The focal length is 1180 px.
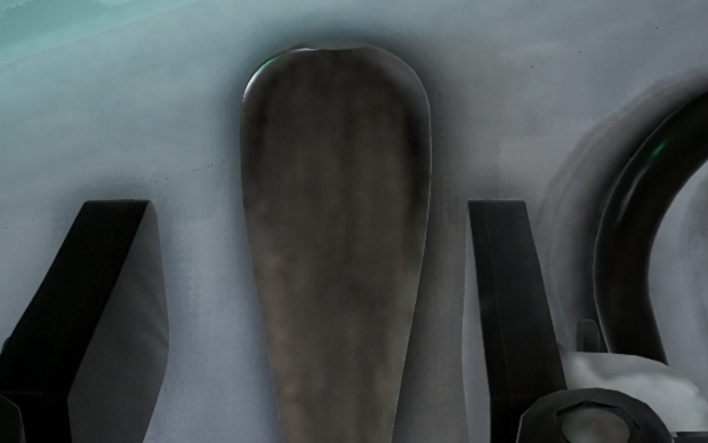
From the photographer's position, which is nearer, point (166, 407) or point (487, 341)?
point (487, 341)

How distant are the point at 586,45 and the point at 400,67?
0.02 m

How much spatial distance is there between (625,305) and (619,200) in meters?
0.01

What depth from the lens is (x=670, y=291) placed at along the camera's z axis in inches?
6.67

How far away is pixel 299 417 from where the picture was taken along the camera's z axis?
0.502 feet

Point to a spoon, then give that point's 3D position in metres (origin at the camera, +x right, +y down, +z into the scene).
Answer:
[350, 202], at (0.000, -0.002, 0.140)

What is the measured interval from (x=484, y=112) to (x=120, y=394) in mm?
54

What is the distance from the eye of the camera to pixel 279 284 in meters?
0.15

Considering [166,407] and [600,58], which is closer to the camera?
[600,58]

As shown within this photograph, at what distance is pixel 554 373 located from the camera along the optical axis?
0.10 m

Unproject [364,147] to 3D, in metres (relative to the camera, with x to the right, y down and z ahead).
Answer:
(0.001, -0.009, 0.136)

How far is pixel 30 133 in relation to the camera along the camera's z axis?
0.14 metres

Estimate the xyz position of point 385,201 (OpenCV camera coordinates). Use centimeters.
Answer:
(0.4, -0.2, 14.0)

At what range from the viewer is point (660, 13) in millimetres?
133

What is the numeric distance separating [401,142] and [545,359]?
4.3 cm

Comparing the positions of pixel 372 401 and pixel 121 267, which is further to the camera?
pixel 372 401

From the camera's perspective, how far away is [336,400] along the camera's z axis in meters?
0.15

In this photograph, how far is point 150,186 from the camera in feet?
0.48
